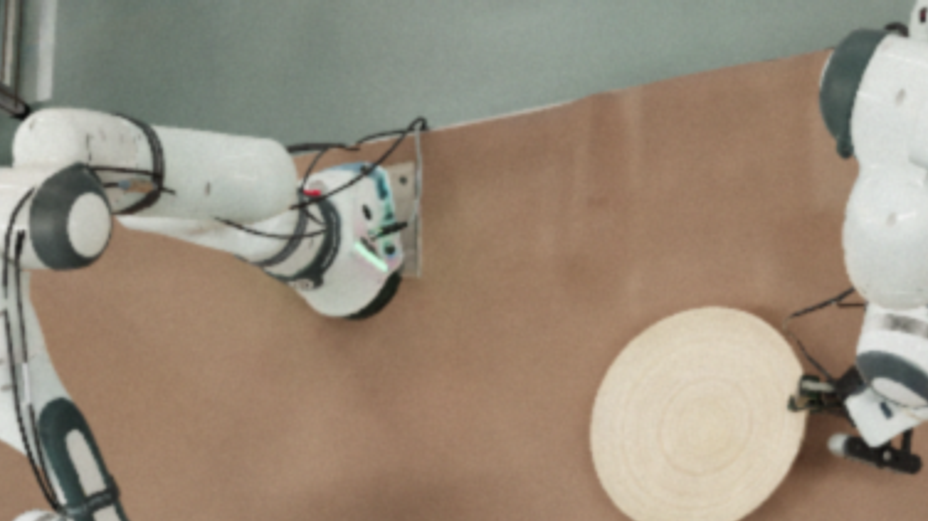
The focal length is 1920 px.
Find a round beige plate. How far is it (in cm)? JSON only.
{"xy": [679, 440], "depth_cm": 245.5}
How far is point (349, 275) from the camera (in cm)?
262.1
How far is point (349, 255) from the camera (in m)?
2.60
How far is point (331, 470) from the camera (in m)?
2.66
